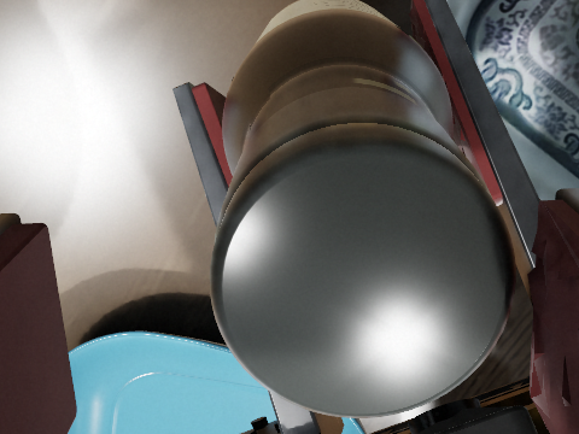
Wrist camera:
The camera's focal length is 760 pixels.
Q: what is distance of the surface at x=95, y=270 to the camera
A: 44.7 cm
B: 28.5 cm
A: B: 28.5 cm
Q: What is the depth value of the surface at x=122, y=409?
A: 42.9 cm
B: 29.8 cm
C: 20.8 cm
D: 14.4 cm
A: B: 29.8 cm
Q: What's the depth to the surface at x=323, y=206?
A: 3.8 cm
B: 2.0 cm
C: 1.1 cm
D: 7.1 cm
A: D: 7.1 cm
